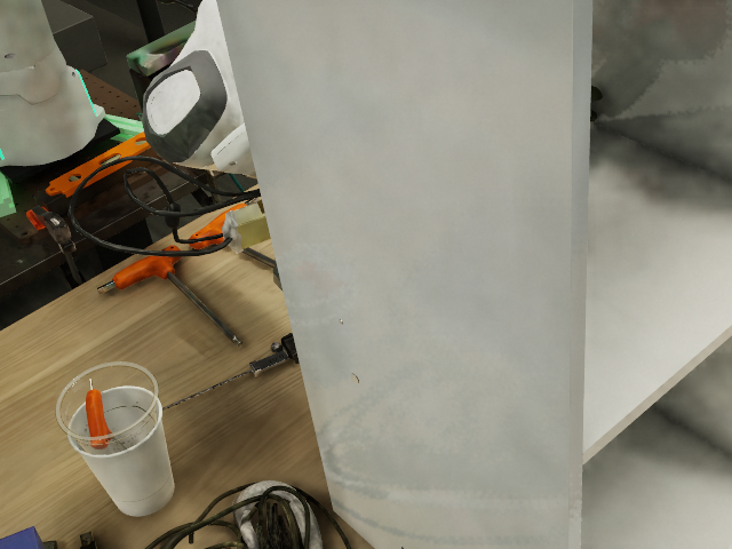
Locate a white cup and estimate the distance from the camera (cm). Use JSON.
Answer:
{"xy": [124, 477], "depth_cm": 94.2}

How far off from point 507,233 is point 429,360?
0.162 meters

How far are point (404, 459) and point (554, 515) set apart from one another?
16.8 centimetres

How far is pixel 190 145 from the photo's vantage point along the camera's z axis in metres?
0.897

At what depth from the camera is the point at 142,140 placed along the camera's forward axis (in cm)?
142.5

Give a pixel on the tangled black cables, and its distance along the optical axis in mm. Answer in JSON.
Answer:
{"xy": [299, 507], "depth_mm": 955}

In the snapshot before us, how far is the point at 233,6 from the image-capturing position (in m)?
0.621

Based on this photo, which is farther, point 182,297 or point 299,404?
point 182,297

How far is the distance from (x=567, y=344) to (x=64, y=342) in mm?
836

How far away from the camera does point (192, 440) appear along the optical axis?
1061 millimetres

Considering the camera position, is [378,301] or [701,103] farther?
[701,103]

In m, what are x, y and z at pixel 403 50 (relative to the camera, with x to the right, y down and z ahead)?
(0.019, -0.114, 0.506)

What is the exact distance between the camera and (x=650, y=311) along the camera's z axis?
0.671 m

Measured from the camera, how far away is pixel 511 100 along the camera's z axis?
45.9 cm

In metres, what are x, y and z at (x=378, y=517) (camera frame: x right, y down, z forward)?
(0.011, 0.214, 0.879)

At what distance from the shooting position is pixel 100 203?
4.500 ft

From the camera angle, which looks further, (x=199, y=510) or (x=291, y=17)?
(x=199, y=510)

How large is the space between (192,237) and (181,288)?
0.095 meters

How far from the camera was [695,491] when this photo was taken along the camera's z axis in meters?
0.913
